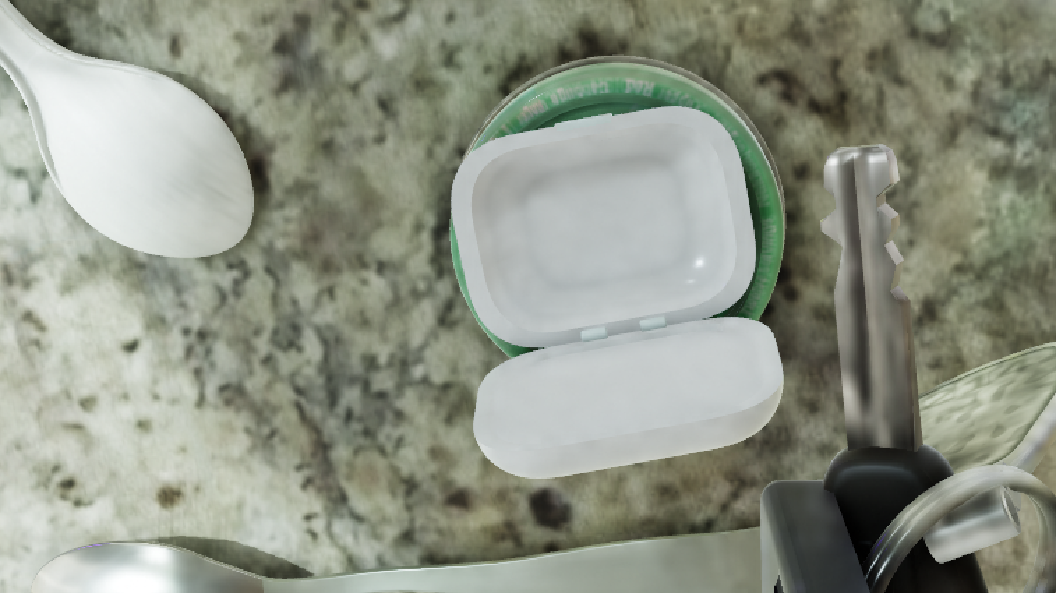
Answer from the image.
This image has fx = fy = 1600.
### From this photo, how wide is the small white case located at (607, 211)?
approximately 5.8cm

